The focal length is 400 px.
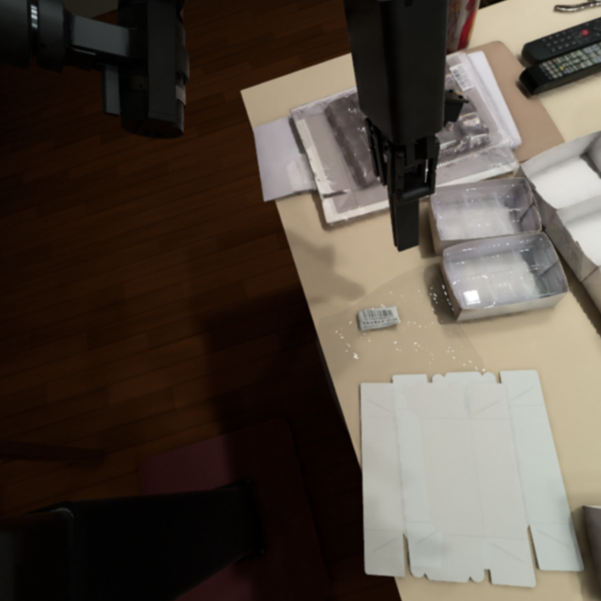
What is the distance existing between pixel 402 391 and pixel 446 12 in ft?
1.21

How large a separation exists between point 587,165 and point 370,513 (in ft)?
1.80

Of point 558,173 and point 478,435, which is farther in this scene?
point 558,173

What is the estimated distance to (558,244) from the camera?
524 millimetres

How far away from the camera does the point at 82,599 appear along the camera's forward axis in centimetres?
42.4

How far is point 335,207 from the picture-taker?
23.16 inches

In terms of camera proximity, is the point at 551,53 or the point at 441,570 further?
the point at 551,53

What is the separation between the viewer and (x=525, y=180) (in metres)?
0.53

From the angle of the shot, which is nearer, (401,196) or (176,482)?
(401,196)

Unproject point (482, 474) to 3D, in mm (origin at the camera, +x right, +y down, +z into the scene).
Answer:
(198, 190, 437)

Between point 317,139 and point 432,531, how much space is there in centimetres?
54.7

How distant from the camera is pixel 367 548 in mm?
424

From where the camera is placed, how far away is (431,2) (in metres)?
0.25

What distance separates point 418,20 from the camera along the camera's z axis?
0.832 feet

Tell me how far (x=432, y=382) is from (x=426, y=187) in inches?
9.40

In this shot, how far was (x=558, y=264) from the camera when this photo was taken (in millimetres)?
482

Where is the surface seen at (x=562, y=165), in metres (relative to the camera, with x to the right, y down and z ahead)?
(0.370, -0.190, 0.577)
